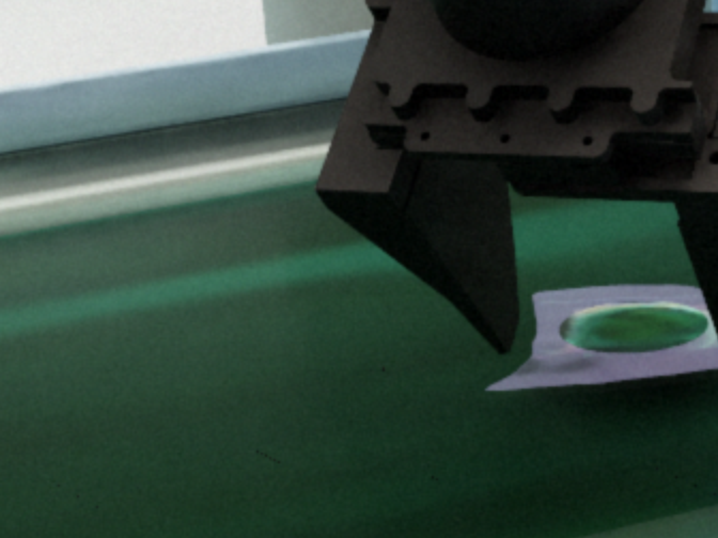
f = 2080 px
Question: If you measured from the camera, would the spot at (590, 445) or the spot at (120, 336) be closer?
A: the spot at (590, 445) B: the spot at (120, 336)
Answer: A

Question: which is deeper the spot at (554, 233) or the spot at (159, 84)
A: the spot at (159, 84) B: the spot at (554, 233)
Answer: A

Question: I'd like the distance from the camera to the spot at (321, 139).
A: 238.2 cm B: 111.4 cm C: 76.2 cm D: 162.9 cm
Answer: C

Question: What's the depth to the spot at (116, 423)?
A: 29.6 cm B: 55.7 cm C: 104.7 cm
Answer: B

